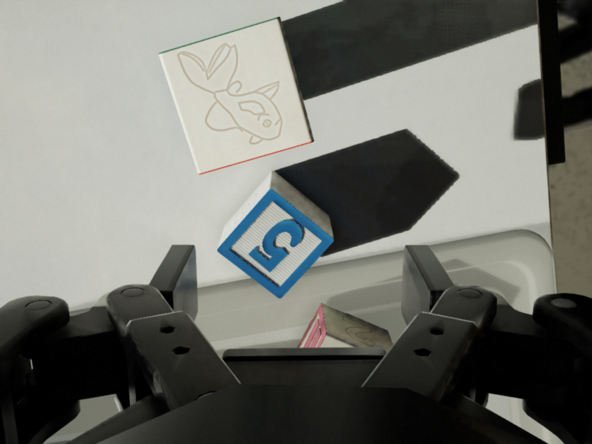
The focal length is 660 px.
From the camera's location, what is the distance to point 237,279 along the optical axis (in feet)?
0.880

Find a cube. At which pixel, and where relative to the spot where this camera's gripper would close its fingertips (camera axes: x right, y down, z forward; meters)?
(243,106), offset (-0.014, -0.042, -0.040)

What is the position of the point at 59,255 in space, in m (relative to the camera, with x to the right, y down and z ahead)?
(-0.094, 0.013, 0.264)

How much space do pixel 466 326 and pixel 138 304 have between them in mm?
67

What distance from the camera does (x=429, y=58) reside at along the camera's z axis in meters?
0.245

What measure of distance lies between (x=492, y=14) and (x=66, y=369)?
0.188m

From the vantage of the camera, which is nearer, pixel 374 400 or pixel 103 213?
pixel 374 400

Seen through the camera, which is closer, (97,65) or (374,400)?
(374,400)

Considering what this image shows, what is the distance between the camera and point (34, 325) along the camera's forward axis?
0.435 ft

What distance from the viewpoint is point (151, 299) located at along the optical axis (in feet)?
0.472

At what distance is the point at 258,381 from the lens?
11.4 cm

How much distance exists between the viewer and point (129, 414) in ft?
0.344

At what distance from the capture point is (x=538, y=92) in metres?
0.249

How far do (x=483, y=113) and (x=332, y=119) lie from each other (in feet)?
0.187

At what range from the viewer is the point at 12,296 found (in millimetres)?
269

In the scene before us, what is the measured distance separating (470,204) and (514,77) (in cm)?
5.0

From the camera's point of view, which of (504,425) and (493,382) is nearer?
(504,425)

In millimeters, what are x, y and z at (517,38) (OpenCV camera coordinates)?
(81, -67, 243)
